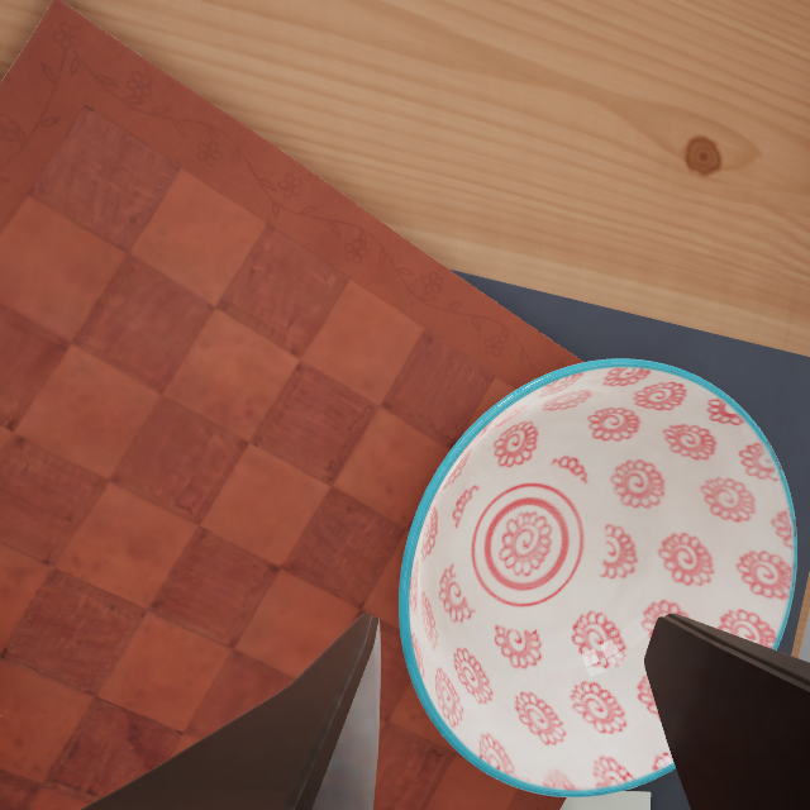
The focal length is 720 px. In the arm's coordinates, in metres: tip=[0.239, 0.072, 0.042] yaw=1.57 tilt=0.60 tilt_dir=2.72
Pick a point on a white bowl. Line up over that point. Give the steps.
White bowl: pixel (510, 663)
Going straight down, the gripper lands at: (345, 474)
Offset right in the picture ≈ 0.048 m
Offset up in the picture ≈ -0.059 m
Picture right, in the arm's axes = (cos(yaw), sin(yaw)) = (cos(1.57), sin(1.57)) = (0.001, 1.000)
Picture up, in the arm's axes = (-sin(yaw), cos(yaw)) = (-1.000, 0.001)
Move = offset right × picture right + offset up × picture up = 0.048 × (0.001, 1.000) + (-0.059) × (-1.000, 0.001) = (0.059, 0.048) m
Goal = tip + move = (0.239, 0.072) + (0.059, 0.048) = (0.298, 0.120) m
Length of the move = √(0.059² + 0.048²) = 0.076 m
Lined up before the move (within 0.02 m)? 0.076 ≥ 0.02, so no
